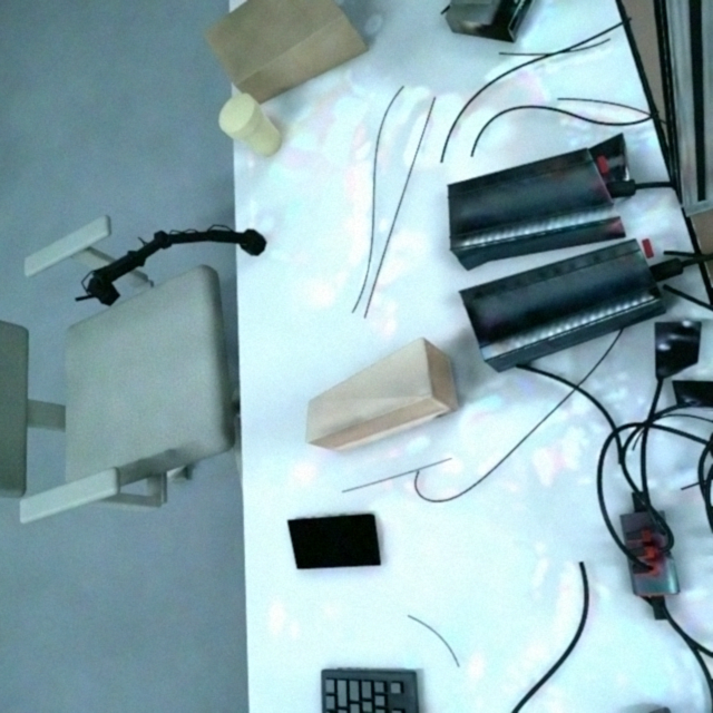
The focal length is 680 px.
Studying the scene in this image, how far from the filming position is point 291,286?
45.52 inches

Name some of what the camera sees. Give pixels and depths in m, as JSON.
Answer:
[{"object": "light tan block", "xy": [407, 374], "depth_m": 0.894}, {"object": "flat black rectangle", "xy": [353, 548], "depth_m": 0.957}, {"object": "power supply", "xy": [519, 330], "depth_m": 0.882}, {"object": "office chair", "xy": [130, 390], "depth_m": 1.587}, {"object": "cup", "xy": [254, 126], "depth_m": 1.175}]

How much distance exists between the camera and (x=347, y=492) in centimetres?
100.3

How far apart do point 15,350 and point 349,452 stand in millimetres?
1062

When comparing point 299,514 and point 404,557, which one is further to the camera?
point 299,514

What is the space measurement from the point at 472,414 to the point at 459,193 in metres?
0.318

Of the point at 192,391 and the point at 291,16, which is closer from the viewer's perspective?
the point at 291,16

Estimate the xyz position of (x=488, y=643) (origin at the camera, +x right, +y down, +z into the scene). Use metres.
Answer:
(0.166, 0.360, 0.854)

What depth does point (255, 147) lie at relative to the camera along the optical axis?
1229mm

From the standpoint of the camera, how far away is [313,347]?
3.613 ft

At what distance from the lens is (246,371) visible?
1153 millimetres

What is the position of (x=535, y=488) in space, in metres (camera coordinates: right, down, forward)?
(0.230, 0.170, 0.877)

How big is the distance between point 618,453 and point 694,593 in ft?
0.563

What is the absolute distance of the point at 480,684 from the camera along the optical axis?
845 mm

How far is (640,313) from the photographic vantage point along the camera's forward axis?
0.840 meters

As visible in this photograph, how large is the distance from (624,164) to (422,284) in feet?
1.056

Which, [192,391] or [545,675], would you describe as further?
[192,391]

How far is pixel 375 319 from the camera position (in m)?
1.059
